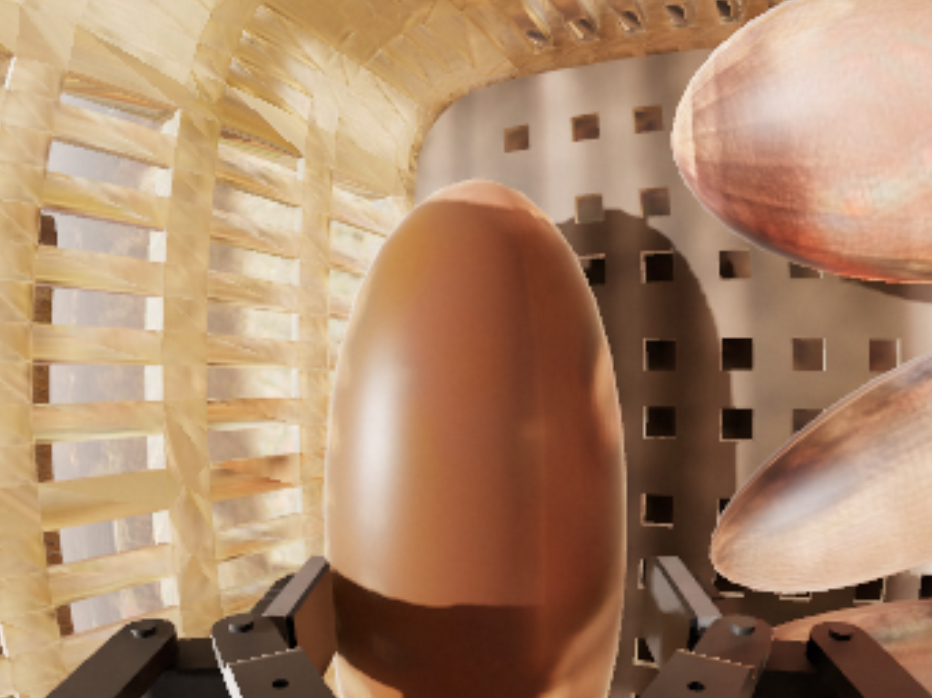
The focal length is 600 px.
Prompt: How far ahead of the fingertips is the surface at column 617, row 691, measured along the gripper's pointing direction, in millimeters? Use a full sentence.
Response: The fingertips would come level with the surface at column 617, row 691 after a forward move of 12 mm.

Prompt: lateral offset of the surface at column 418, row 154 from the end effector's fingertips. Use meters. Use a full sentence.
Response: The sideways correction needed to align the end effector with the surface at column 418, row 154 is 0.026 m left.

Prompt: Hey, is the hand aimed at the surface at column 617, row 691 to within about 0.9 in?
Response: no

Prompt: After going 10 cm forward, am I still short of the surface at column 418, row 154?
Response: no

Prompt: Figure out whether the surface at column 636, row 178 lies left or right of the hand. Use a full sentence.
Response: The surface at column 636, row 178 lies to the gripper's right.

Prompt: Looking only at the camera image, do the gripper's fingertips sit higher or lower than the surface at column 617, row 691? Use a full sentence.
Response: The gripper's fingertips are higher in the camera image.

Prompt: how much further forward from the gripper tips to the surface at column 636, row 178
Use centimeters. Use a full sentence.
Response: In the gripper's forward direction, the gap from the tips to the surface at column 636, row 178 measures 2.5 cm.

